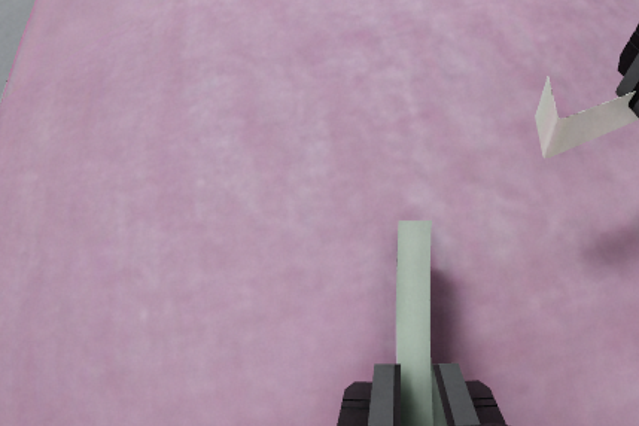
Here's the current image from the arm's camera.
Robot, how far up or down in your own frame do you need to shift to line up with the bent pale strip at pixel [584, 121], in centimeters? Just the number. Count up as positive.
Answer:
7.3
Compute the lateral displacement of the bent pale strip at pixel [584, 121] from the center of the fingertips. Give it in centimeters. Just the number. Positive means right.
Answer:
5.0
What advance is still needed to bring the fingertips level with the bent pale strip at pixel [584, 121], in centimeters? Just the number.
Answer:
2.7
